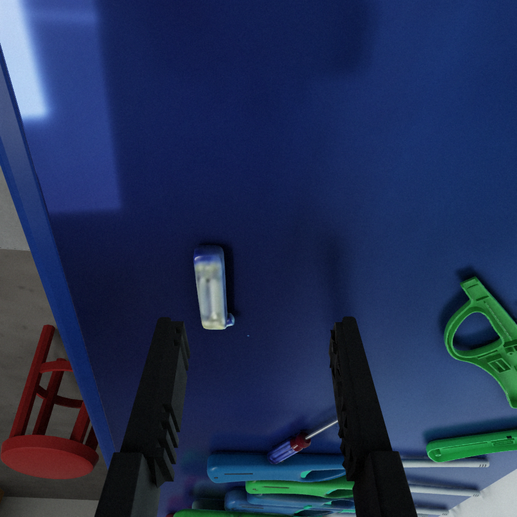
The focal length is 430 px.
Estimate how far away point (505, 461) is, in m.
0.419
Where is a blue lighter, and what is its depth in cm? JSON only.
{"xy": [217, 468], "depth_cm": 38.8}
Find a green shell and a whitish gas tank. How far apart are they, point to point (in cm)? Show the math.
Green shell: at (496, 355), depth ≈ 27.4 cm
Whitish gas tank: at (208, 268), depth ≈ 20.7 cm
Gap in the image plane ≈ 18.7 cm
Depth gap = 27.4 - 20.7 = 6.7 cm
Straight-line distance = √(gap in the image plane² + depth gap²) = √(18.7² + 6.7²) = 19.9 cm
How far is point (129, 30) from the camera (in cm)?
13.9
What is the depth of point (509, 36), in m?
0.140
